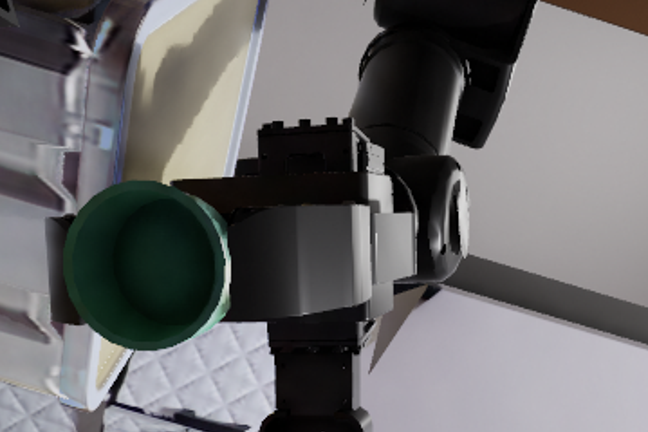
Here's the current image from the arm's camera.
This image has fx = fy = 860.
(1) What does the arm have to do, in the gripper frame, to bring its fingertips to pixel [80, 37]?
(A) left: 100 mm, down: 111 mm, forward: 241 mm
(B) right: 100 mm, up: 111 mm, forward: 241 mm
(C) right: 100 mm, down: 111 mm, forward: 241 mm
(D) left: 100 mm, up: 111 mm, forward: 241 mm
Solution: (D)
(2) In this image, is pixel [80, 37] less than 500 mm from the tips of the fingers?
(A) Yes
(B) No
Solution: (A)
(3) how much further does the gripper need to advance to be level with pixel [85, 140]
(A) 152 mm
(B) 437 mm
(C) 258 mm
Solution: (C)
